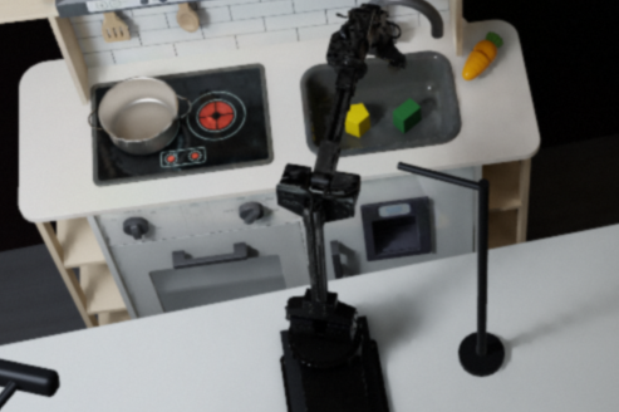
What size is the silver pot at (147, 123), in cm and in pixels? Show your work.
True span ≈ 12.4 cm
Opposite edges: (116, 145), (165, 81)
Span in pixels = √((165 − 116)² + (145 − 81)²) = 81 px
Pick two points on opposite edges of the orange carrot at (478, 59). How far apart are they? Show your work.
True span ≈ 9.3 cm
Opposite edges: (463, 78), (499, 35)
Span in pixels = √((499 − 463)² + (78 − 35)²) = 56 px
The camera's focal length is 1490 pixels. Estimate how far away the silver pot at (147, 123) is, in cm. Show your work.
Depth = focal length × true span / span in pixels = 1490 × 12.4 / 81 = 228.1 cm
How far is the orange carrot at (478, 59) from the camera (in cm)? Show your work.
Depth = focal length × true span / span in pixels = 1490 × 9.3 / 56 = 247.4 cm
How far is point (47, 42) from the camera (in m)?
3.127
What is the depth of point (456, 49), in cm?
238.2
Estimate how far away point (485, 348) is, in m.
2.217
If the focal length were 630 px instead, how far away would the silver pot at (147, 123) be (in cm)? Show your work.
Depth = focal length × true span / span in pixels = 630 × 12.4 / 81 = 96.4 cm
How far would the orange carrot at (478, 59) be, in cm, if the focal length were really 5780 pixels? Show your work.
Depth = focal length × true span / span in pixels = 5780 × 9.3 / 56 = 959.9 cm
